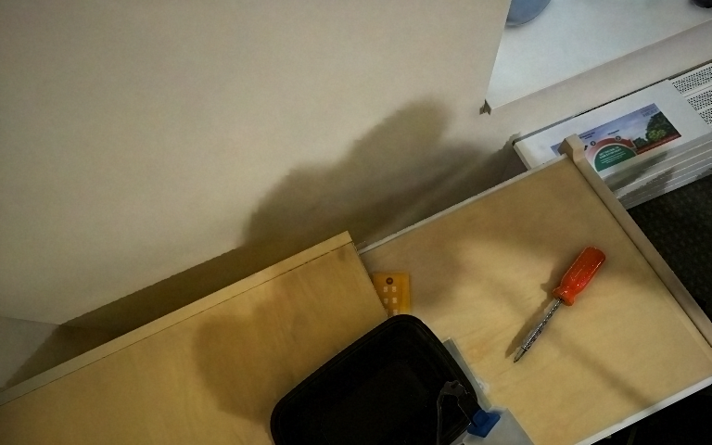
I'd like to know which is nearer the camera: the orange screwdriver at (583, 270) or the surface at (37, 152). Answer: I'd say the surface at (37, 152).
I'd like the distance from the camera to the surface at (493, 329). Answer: The depth is 0.566 m.
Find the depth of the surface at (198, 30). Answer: That's 0.334 m.
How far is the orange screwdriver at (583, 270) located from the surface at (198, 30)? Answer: Roughly 0.524 m in a straight line.
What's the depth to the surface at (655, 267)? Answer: It's roughly 0.565 m from the lens.
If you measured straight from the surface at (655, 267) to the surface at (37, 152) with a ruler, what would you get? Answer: That's roughly 0.731 m.
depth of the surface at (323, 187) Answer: The depth is 0.647 m.
